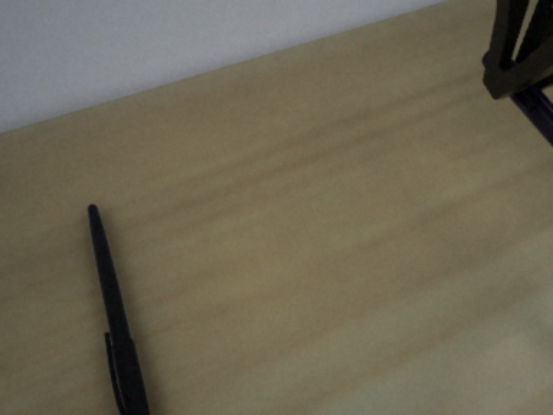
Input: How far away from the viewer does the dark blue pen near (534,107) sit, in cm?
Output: 25.7
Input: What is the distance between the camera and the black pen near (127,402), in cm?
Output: 23.1
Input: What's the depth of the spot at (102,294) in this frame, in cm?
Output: 27.0
